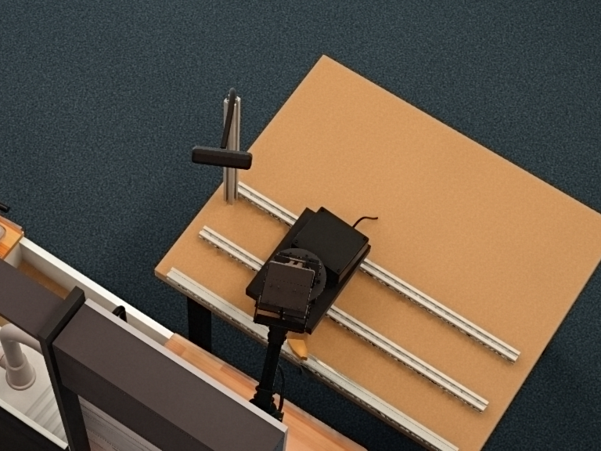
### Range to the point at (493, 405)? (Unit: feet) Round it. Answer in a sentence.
Its depth is about 8 feet.

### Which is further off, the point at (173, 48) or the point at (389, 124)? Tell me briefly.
Farther: the point at (173, 48)

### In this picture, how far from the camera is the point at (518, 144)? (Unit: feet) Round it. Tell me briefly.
Estimated at 11 feet.

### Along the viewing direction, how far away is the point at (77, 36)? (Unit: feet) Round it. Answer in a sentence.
It's roughly 12 feet from the lens.

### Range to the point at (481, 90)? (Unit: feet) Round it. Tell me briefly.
Maybe 12 feet.

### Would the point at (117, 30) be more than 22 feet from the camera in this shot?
No

